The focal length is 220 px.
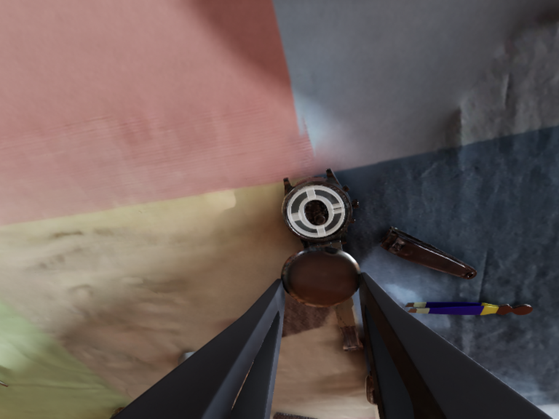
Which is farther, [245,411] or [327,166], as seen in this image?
[327,166]

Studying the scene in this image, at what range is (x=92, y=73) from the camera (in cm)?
13.6

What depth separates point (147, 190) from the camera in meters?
0.164

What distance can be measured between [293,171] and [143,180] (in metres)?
0.097

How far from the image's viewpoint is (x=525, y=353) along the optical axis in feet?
0.577

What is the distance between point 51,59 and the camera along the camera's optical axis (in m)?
0.137

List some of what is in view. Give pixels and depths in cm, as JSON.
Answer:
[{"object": "dark wristwatch", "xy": [306, 241], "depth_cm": 15.1}, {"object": "dark brown nail clipper", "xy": [406, 249], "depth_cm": 13.5}, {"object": "white spacer ring", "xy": [327, 201], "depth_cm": 13.3}]

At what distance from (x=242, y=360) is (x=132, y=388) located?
1.077 feet

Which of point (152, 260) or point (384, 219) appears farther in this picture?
point (152, 260)

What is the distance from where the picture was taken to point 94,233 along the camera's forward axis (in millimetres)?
190

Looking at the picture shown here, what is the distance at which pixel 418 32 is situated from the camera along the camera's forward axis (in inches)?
3.76

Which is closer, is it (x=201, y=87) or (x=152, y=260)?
(x=201, y=87)

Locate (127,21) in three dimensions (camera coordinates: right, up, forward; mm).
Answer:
(-69, 90, 121)

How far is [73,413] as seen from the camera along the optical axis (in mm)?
351

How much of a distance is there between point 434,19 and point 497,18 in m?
0.029

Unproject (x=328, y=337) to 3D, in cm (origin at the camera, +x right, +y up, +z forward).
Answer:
(5.0, -12.1, 20.6)

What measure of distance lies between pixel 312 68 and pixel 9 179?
0.681 feet

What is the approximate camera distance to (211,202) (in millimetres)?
160
